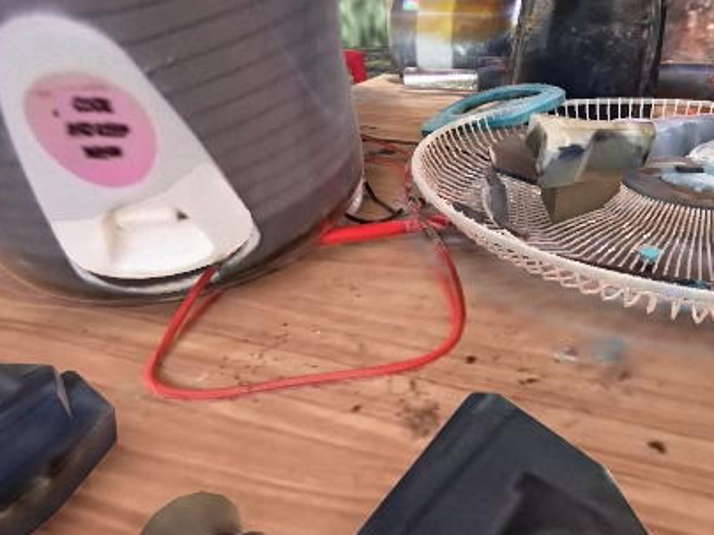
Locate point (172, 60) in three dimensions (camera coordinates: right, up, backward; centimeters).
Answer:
(-5.6, 6.5, -19.2)

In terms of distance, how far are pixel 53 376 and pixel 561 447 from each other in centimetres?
14.5

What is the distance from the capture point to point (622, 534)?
0.073 metres

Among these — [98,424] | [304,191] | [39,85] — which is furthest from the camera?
[304,191]

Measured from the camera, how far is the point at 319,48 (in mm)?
234

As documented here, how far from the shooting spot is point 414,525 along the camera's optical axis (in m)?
0.083

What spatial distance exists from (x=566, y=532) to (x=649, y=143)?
0.265 meters

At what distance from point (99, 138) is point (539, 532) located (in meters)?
0.188

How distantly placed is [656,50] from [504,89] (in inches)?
6.08

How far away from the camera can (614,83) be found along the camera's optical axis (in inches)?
17.54

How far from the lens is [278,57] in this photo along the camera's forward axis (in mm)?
214

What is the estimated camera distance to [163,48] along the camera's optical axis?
189 millimetres

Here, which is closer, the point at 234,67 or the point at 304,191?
the point at 234,67

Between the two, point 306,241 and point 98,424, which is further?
point 306,241

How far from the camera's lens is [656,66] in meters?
0.457

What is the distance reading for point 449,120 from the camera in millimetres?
423

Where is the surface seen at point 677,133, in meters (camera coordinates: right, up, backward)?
(0.229, 0.095, -0.335)
